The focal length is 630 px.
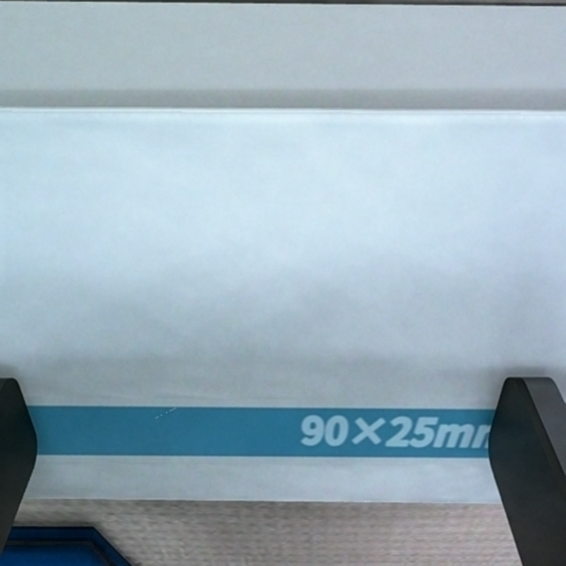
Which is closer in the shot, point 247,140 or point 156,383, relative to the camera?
point 247,140

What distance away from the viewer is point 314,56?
0.293ft

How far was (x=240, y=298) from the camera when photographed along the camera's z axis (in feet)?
0.322

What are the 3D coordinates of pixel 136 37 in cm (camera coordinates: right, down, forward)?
(-2.1, -3.6, 9.2)

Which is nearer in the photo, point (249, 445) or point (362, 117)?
point (362, 117)

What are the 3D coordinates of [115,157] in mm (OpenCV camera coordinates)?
(-21, -16, 81)

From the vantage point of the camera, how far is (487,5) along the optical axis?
0.323ft

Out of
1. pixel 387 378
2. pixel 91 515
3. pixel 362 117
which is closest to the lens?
pixel 362 117

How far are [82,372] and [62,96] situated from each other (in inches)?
1.94

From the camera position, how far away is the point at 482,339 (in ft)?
0.342

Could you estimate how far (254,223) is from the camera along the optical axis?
0.088 m

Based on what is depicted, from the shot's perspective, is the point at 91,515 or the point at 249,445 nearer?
the point at 249,445

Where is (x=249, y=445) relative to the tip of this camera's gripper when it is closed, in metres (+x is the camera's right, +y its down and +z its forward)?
(-0.003, 0.013, 0.006)

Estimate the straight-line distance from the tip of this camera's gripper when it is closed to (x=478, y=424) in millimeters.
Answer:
42

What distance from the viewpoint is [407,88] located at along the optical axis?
8.4cm

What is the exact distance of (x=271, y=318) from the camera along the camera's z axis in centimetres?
10.1

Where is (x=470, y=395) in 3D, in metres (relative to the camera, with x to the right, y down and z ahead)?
(0.034, 0.020, 0.115)

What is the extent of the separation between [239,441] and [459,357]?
0.047 m

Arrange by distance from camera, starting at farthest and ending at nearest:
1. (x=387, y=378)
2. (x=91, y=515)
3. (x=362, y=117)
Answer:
(x=91, y=515) → (x=387, y=378) → (x=362, y=117)

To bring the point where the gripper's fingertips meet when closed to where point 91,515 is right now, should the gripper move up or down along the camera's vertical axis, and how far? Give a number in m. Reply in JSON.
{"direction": "down", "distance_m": 0.084}

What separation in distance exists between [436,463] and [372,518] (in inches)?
6.66

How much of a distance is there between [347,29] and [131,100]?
34mm

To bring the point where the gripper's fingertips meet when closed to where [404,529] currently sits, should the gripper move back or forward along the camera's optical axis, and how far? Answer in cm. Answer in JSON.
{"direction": "forward", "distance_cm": 17.6}

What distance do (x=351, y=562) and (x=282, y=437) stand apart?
24.8cm

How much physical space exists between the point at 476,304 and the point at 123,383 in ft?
0.203

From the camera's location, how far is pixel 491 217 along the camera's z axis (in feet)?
0.285

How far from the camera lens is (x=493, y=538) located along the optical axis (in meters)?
0.305
